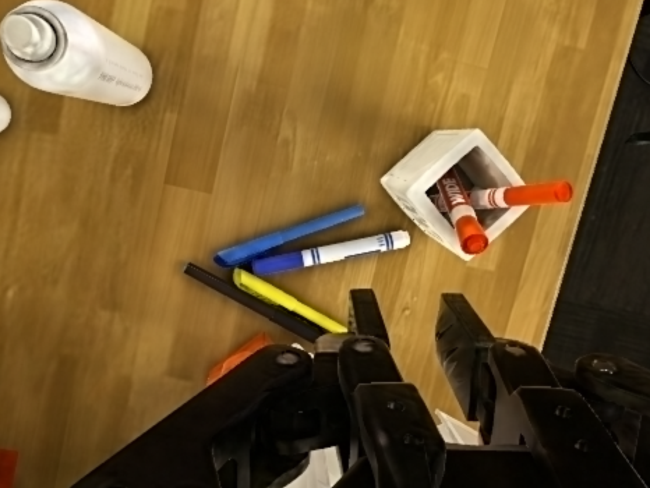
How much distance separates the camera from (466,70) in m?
0.43

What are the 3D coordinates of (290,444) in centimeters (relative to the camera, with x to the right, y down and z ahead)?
(-0.8, 4.4, 11.7)

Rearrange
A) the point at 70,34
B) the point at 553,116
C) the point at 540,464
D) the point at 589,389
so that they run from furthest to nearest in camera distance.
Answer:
the point at 553,116 → the point at 70,34 → the point at 589,389 → the point at 540,464

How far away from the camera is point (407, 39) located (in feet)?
1.39

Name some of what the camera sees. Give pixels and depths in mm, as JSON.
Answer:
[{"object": "blue marker", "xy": [357, 209], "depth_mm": 441}]

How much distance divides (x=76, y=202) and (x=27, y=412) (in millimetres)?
190

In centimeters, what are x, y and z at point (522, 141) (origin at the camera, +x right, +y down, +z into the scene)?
(17.4, -9.1, 45.3)

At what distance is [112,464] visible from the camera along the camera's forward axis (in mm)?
83

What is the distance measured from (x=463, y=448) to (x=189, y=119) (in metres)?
0.38

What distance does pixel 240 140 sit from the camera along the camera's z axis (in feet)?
1.41

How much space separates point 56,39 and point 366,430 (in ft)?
0.85

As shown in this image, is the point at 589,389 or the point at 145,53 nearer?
the point at 589,389

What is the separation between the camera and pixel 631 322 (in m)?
1.35

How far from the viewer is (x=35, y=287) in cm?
43.7

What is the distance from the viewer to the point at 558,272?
1.580 ft

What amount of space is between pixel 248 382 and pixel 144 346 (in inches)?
15.07

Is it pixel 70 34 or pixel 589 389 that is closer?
pixel 589 389

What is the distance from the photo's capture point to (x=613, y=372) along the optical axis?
119 millimetres
